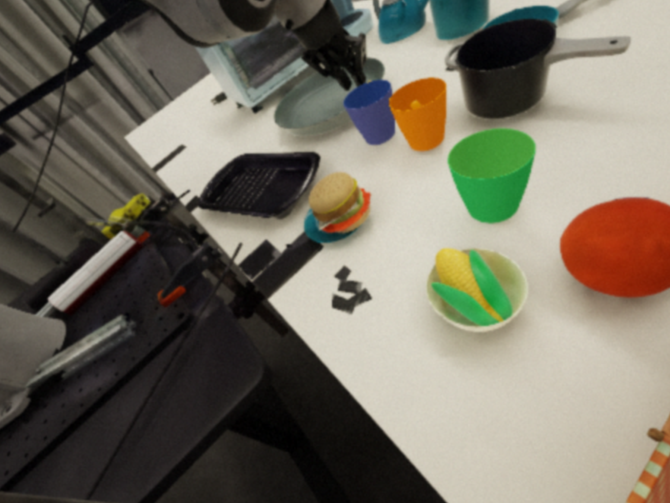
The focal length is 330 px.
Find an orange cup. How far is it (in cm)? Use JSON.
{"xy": [426, 135], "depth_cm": 46.3}
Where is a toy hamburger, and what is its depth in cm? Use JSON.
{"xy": [335, 190], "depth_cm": 40.5}
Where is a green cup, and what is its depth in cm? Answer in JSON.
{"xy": [476, 176], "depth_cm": 38.3}
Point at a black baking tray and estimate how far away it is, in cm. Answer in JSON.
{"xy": [246, 193], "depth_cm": 62.3}
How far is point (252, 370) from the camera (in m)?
0.353
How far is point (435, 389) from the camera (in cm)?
28.6
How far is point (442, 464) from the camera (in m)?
0.252
